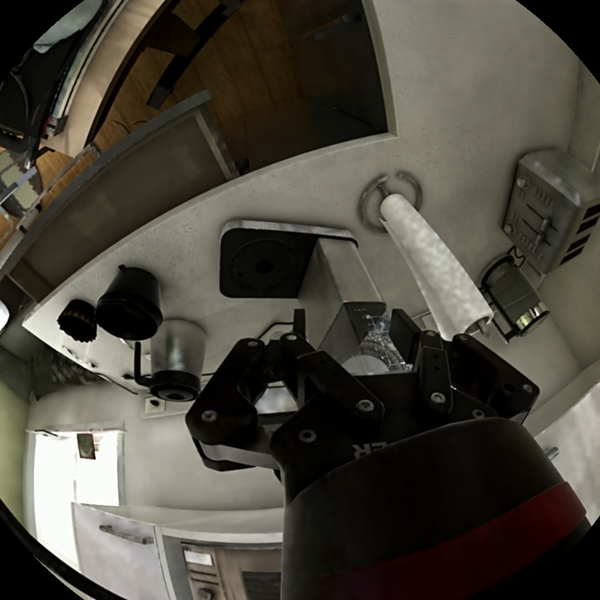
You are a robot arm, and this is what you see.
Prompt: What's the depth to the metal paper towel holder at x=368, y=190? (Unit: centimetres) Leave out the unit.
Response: 42.0

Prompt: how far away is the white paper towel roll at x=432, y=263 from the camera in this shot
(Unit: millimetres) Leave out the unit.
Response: 329

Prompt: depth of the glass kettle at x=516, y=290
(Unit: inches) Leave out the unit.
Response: 23.3

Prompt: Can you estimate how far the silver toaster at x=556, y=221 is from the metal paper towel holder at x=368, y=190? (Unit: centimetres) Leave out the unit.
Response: 45.1

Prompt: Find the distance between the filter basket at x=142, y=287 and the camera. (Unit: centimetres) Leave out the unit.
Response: 42.2

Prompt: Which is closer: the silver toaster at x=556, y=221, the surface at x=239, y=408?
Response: surface at x=239, y=408

